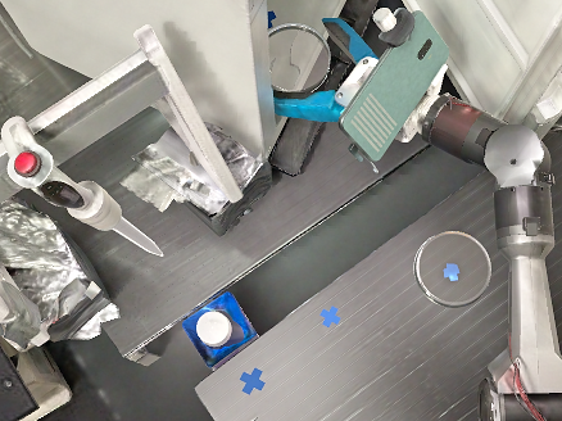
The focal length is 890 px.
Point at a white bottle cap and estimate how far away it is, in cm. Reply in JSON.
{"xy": [216, 322], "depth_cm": 105.8}
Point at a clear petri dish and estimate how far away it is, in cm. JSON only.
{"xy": [443, 271], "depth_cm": 109.6}
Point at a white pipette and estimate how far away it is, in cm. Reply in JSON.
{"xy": [26, 168], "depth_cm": 73.2}
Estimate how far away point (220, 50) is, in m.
0.826
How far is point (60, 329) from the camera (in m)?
1.011
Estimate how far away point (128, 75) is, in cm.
77.2
